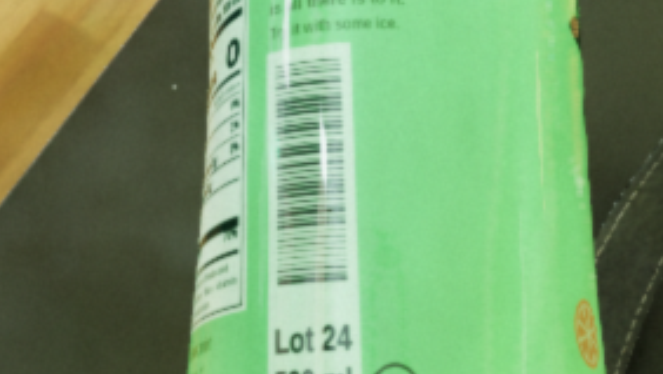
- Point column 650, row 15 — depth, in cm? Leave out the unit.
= 48
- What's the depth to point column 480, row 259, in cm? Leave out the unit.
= 15
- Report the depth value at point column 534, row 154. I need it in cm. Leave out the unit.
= 16
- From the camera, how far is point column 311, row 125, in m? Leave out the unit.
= 0.16
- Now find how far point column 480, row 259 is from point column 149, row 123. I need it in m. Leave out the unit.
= 0.29
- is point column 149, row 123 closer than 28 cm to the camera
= No
